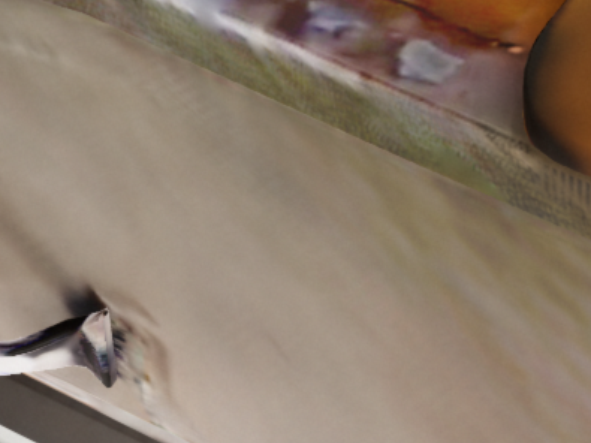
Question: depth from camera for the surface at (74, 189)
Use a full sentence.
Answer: The camera sees the surface at (74, 189) at a depth of 1.009 m.

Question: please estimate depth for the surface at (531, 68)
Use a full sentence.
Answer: From the lens, the surface at (531, 68) is about 0.881 m away.

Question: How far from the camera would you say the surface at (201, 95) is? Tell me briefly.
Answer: The depth of the surface at (201, 95) is 0.948 m.

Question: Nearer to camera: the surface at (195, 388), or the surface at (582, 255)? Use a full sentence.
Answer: Between the surface at (582, 255) and the surface at (195, 388), the nearer to the camera turns out to be the surface at (582, 255).

